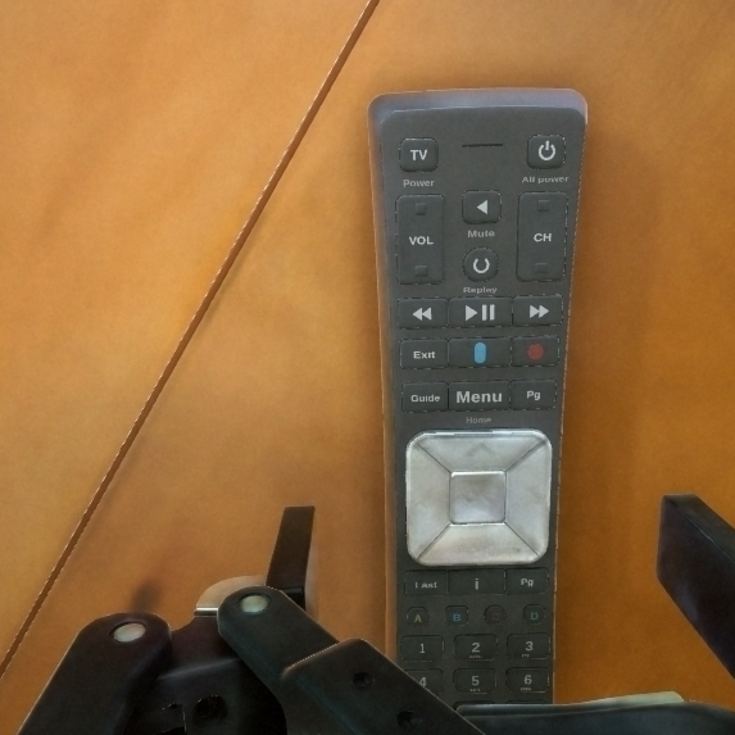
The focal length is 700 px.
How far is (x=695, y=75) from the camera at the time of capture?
167mm

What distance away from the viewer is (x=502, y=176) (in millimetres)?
146

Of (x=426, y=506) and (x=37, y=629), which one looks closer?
(x=426, y=506)

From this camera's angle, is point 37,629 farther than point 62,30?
Yes

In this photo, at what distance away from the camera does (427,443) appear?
0.520ft

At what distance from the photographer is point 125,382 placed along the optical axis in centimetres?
18.6

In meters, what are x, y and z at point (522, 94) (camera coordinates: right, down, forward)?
(0.033, -0.057, 0.147)

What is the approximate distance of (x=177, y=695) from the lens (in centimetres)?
10.4

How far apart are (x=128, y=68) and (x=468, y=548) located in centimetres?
14.0

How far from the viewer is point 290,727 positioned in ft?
0.309

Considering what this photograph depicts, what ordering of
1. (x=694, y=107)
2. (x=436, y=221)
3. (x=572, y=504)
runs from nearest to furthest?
(x=436, y=221) → (x=694, y=107) → (x=572, y=504)

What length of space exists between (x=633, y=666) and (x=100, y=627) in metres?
0.163

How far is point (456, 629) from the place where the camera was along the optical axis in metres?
0.172

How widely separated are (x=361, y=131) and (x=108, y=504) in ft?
0.398

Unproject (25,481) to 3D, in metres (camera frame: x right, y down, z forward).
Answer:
(-0.094, 0.032, 0.193)

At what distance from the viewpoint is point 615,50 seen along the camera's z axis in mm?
166

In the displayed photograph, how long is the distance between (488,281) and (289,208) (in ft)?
0.182

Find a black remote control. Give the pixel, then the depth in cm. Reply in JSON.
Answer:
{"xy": [449, 252], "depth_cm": 15.0}
